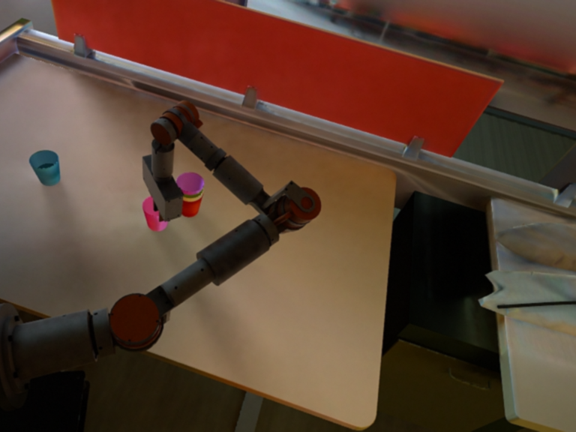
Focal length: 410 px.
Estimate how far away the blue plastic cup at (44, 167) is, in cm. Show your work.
Physical size ≈ 10.2 cm
Endpoints: (43, 150), (46, 185)
Size in pixels = √((46 − 43)² + (185 − 150)²) = 35 px
Distance from the camera = focal length × physical size ÷ size in pixels = 410 × 10.2 ÷ 35 = 119.5 cm
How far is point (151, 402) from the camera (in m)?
1.564
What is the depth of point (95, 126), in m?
1.400
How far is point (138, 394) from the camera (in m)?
1.575
